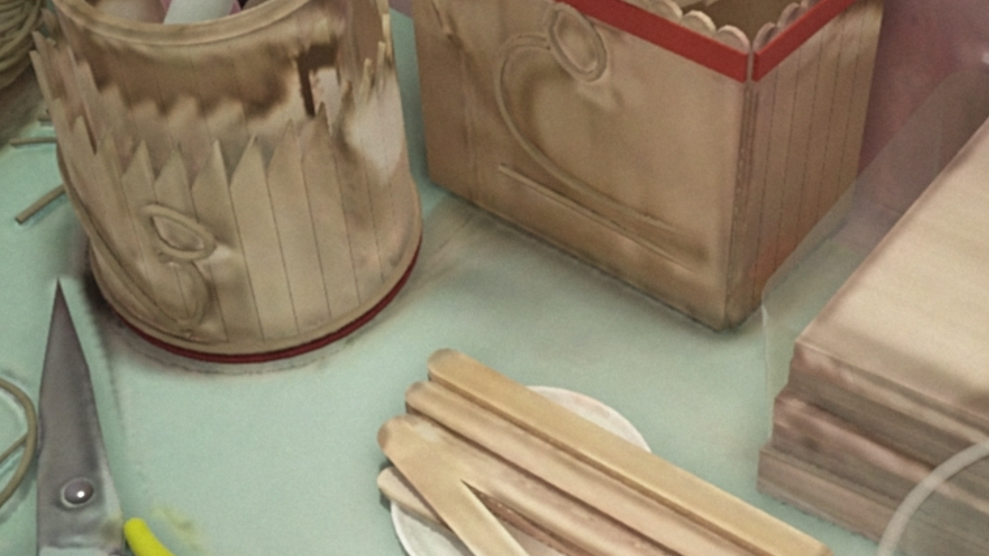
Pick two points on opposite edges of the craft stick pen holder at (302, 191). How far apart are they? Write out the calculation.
True size ≈ 9.1 cm
Opposite edges: (56, 141), (398, 84)
Apparent size = √((398 − 56)² + (141 − 84)²) = 347 px
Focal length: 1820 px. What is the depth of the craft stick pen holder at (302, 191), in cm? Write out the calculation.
Depth = focal length × true size ÷ apparent size = 1820 × 9.1 ÷ 347 = 47.7 cm
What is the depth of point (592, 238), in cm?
53.7
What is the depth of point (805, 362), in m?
0.453
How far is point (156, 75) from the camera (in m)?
0.453
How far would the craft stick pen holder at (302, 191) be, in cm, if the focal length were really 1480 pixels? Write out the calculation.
Depth = focal length × true size ÷ apparent size = 1480 × 9.1 ÷ 347 = 38.8 cm
